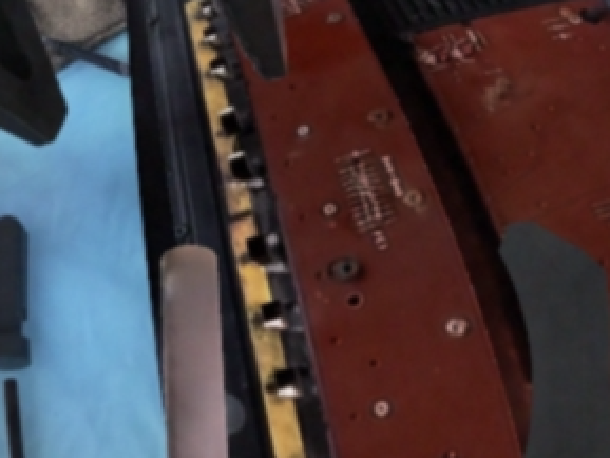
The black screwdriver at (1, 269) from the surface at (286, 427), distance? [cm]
Around 14.7 centimeters, point to point.
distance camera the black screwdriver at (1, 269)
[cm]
The camera is 21.1 centimeters from the black screwdriver at (1, 269).
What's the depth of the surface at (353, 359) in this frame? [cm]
Close to 15.4 centimeters.
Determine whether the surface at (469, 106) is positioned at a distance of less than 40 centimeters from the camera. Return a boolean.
True
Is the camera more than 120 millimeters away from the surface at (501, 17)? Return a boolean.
True
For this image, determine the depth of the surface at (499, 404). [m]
Somewhere near 0.139 meters.
